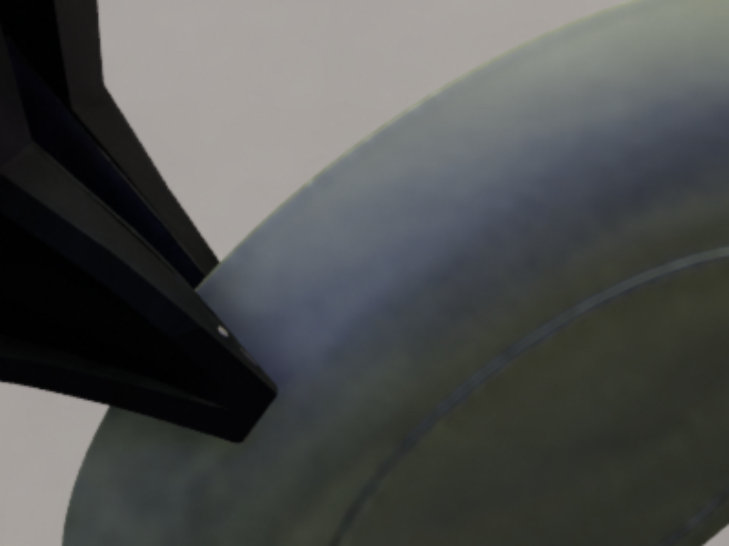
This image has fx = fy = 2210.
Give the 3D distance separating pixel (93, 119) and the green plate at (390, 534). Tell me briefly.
Approximately 94 mm.
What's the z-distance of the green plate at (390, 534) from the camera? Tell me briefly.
Estimated at 398 mm.
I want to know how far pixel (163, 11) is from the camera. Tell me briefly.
Pixel (163, 11) sits about 904 mm away.
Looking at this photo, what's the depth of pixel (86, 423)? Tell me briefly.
Roughly 919 mm from the viewpoint.
